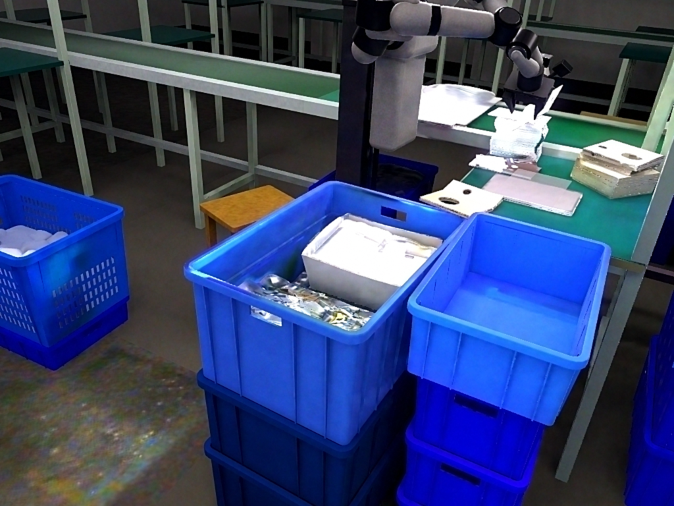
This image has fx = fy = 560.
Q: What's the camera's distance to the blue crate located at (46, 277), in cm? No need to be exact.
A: 183 cm
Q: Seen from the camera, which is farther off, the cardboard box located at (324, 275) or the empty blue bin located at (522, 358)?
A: the cardboard box
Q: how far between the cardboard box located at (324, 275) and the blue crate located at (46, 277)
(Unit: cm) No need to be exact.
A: 99 cm
